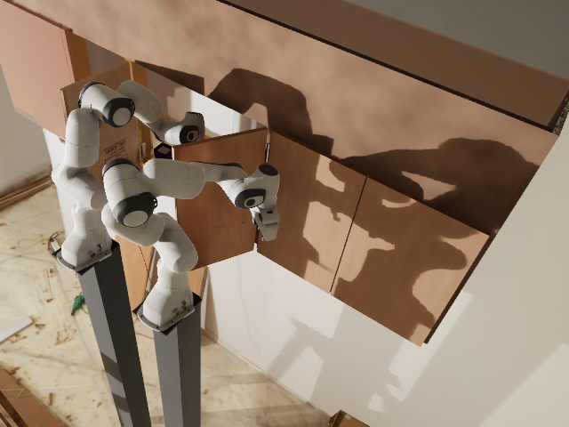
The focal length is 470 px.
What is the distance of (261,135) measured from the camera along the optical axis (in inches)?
69.87

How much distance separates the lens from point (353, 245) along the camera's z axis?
186.0 cm

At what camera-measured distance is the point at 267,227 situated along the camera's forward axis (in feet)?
5.361

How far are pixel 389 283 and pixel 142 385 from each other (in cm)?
184.1

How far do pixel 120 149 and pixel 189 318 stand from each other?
874mm

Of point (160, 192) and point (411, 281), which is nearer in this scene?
point (160, 192)

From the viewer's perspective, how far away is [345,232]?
1844 millimetres

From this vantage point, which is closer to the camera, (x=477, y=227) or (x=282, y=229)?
(x=477, y=227)

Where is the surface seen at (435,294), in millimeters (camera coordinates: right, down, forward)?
(561, 303, 1762)

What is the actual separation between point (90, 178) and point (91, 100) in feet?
0.933

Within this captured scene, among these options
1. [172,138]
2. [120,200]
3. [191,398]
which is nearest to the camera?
[120,200]

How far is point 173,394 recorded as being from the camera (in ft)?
7.477

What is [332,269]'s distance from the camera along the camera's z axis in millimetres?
2010

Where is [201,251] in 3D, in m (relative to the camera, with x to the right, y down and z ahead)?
(-0.361, 0.164, 2.055)

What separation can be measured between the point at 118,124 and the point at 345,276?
1.063 metres

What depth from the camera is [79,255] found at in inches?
73.77

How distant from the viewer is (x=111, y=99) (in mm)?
1597

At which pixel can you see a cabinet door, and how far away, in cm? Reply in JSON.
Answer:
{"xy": [354, 217], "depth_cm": 179.5}
